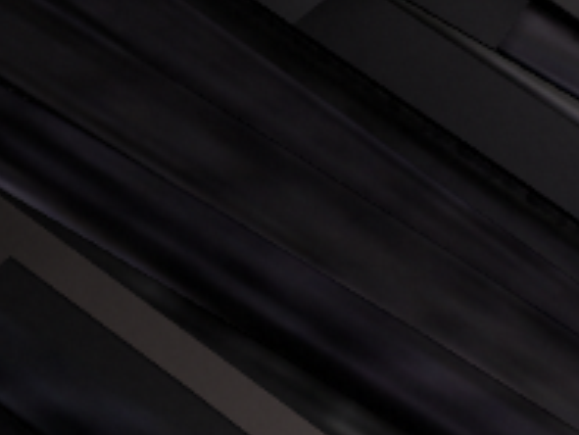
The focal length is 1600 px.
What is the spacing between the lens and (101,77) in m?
0.192

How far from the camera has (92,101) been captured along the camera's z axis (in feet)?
0.622

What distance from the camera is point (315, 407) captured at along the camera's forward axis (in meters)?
0.166

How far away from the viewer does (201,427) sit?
0.161m

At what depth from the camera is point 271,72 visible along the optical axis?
200 millimetres

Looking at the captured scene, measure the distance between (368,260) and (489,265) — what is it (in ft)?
0.051

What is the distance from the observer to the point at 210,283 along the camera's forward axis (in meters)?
0.174

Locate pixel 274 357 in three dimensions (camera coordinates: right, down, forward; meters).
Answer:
(-0.001, 0.015, 0.169)

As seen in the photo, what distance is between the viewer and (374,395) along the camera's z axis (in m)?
0.169

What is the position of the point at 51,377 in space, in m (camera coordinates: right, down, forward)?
(-0.023, 0.016, 0.161)

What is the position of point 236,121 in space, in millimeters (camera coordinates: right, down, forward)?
(-6, -11, 191)

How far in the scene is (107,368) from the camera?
163mm

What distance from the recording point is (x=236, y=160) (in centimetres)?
18.8
